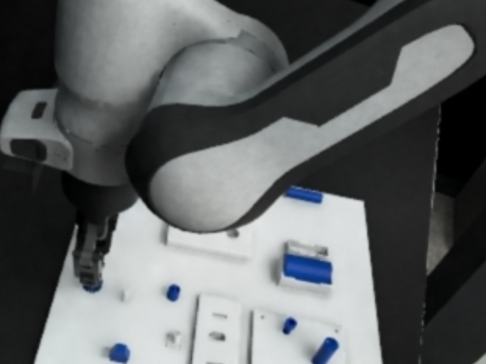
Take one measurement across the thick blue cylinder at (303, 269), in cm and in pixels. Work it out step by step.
True size ≈ 6.0 cm
Opposite edges: (282, 265), (330, 274)
Size in pixels = √((330 - 282)² + (274 - 265)²) = 49 px
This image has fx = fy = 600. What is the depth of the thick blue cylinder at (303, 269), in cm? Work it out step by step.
Distance = focal length × true size / size in pixels = 600 × 6.0 / 49 = 73.5 cm
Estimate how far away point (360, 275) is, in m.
0.782
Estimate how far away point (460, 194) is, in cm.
209.3
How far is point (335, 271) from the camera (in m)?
0.778
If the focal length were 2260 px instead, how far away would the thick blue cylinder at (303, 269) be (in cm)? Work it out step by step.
Distance = focal length × true size / size in pixels = 2260 × 6.0 / 49 = 276.7 cm
